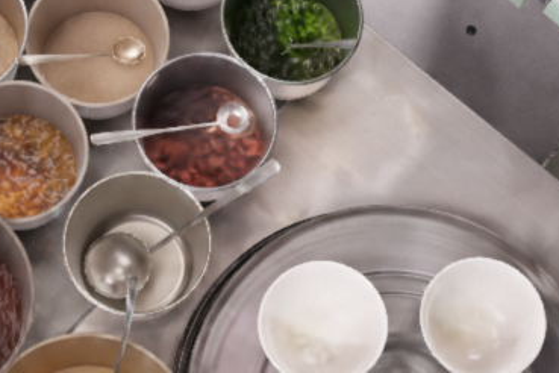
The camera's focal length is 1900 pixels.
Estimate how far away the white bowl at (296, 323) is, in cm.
169.2
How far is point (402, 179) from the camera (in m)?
1.84
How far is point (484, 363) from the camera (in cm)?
173.8
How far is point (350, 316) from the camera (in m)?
1.75
